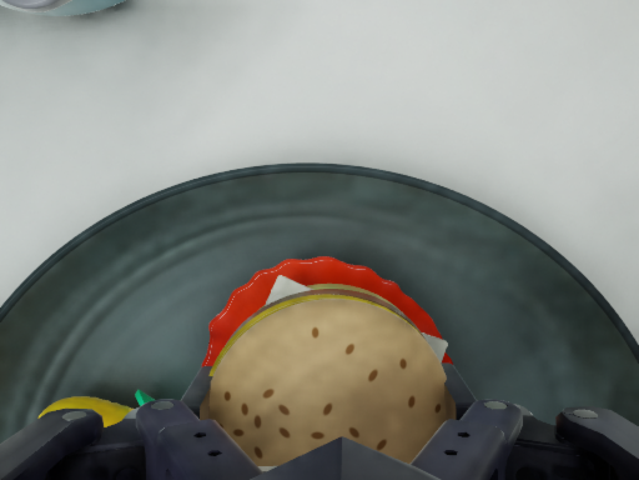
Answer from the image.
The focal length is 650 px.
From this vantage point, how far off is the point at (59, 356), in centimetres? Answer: 23.2 cm.
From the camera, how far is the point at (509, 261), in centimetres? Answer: 22.1 cm.
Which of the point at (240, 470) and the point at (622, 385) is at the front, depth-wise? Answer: The point at (240, 470).
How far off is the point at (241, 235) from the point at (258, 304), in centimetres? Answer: 3.2 cm.
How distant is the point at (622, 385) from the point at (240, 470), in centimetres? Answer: 16.2 cm.
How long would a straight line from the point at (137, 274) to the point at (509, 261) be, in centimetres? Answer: 13.0 cm.
